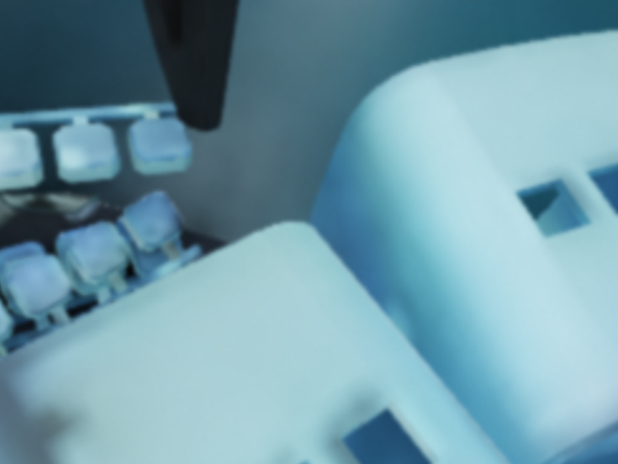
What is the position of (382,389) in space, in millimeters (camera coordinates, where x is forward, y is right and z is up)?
(97, 9, -19)

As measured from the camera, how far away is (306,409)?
3.66 inches

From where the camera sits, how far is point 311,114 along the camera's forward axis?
0.22 meters

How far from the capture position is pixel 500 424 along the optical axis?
0.11m

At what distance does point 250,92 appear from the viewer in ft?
0.74

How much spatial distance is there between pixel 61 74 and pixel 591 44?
0.14 meters

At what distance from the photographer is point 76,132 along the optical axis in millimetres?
145

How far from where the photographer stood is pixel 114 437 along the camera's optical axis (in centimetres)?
8.7

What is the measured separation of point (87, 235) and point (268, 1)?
0.12 meters

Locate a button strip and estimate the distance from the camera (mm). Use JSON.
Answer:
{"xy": [172, 147], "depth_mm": 147}

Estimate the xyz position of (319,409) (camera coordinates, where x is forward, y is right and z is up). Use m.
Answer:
(0.093, 0.001, -0.021)

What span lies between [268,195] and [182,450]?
4.82 inches

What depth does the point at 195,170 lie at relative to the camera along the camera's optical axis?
0.20 metres

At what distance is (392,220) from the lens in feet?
0.43

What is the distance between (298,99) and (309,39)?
0.086ft
